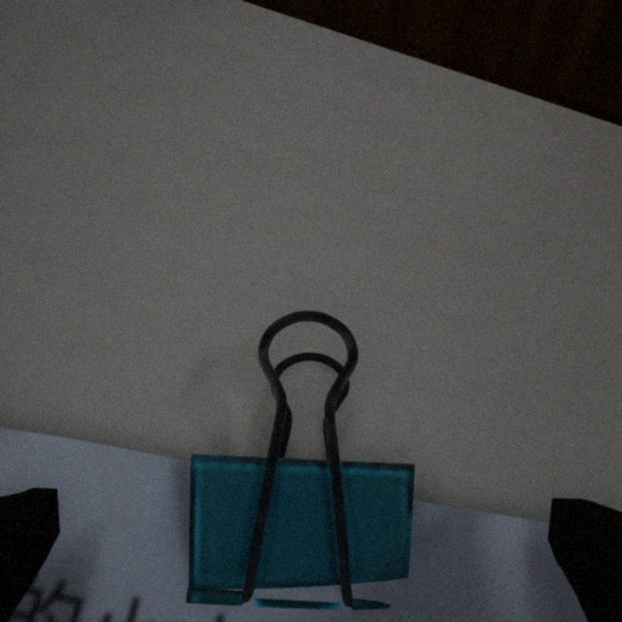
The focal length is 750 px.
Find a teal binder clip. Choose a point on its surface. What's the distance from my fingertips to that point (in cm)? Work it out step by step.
Where the fingertips would meet: pixel (305, 542), depth ≈ 12.0 cm
Teal binder clip: pixel (363, 538), depth ≈ 14.0 cm
Forward = object depth - fingertip depth = 14.0 - 12.0 = 2.0 cm
Right of the fingertips ≈ 1.1 cm
Down from the fingertips ≈ 0.5 cm
Total distance = √(forward² + right² + down²) = √(2.0² + 1.1² + 0.5²) = 2.3 cm
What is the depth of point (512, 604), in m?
0.136
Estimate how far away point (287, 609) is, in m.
0.140
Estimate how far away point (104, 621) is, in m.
0.140
